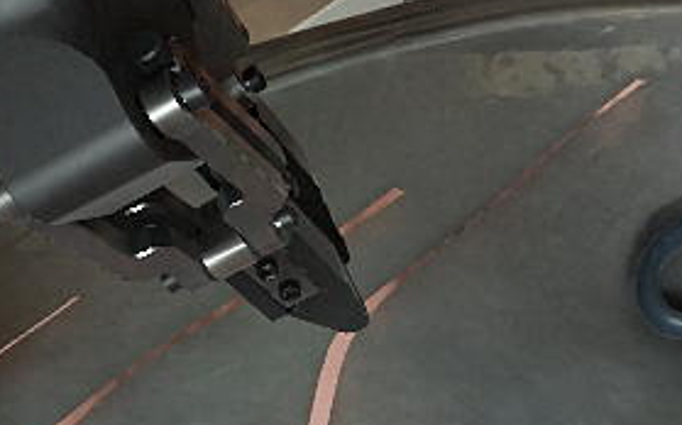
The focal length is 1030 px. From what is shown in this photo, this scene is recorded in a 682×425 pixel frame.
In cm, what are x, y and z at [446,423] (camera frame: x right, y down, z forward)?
(3.8, 7.6, 36.5)

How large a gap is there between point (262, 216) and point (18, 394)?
0.208 m

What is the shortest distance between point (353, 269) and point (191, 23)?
191mm

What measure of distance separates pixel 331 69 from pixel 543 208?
115 mm

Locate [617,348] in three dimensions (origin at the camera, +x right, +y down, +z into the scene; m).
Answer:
(0.105, 0.052, 0.381)

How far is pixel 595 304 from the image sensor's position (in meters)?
0.393

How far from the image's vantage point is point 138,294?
1.311 ft

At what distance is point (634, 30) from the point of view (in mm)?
478

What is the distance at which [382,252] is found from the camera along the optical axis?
409 mm

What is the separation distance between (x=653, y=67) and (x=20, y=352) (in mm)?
293

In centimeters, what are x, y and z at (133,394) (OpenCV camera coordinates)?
(-7.3, 6.5, 37.6)

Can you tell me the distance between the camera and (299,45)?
47.0 cm

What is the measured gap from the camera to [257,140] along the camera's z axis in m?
0.204

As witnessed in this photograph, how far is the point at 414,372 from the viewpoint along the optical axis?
0.378 meters

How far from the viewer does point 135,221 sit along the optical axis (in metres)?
0.213

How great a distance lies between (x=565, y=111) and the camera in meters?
0.450
